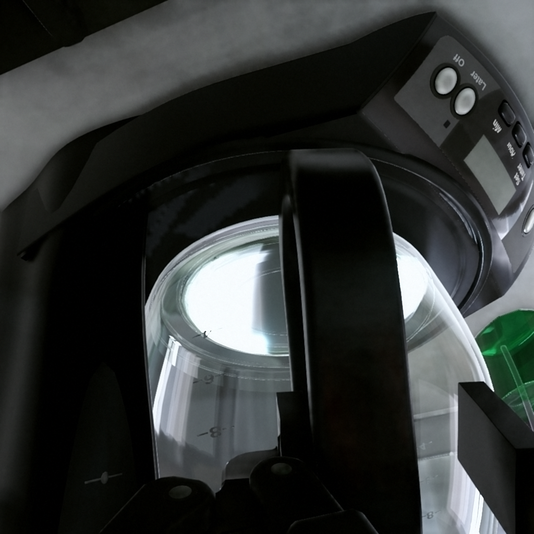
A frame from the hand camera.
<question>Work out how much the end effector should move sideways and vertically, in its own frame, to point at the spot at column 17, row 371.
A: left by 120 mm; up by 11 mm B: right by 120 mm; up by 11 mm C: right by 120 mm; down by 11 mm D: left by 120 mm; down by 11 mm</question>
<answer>D</answer>
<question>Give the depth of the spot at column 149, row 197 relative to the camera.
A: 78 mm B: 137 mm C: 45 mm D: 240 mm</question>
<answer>D</answer>
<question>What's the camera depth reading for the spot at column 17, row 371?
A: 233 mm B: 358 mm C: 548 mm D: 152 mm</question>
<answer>A</answer>
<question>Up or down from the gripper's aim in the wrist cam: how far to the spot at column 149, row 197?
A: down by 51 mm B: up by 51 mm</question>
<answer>B</answer>
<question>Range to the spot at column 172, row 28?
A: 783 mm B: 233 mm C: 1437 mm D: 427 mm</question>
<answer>B</answer>
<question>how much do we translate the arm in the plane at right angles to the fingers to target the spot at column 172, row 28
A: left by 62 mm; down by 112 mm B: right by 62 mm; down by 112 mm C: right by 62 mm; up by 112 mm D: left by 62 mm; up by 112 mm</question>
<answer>D</answer>
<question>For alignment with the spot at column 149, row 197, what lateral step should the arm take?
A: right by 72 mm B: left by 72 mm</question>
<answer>B</answer>
